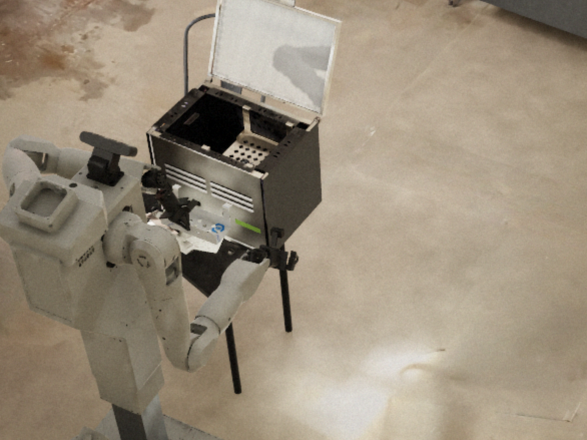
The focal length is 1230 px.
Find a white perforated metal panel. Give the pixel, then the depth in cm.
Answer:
(224,224), 421.4 cm

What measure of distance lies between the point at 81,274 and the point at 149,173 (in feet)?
2.359

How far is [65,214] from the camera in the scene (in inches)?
131.38

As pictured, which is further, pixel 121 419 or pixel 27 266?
pixel 121 419

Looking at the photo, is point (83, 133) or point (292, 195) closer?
point (83, 133)

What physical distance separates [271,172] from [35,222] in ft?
3.516

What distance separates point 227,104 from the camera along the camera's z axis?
4.455 meters

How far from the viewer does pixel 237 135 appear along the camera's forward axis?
14.880 feet

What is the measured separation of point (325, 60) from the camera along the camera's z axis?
4.304 meters

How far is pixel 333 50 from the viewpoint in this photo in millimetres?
4250

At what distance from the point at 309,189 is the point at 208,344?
912 millimetres

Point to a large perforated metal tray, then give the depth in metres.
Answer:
[234, 146], 4.434 metres

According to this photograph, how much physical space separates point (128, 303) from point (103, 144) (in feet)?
1.688

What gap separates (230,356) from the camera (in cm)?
473.1

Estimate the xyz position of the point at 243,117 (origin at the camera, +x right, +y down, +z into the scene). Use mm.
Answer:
(-179, -368, 4441)

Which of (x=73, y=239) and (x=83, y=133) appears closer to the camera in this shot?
(x=73, y=239)

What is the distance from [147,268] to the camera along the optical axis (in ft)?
11.442

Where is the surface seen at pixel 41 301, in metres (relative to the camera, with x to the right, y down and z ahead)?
(-0.722, 0.232, 3.527)

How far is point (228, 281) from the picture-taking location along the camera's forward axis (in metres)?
3.938
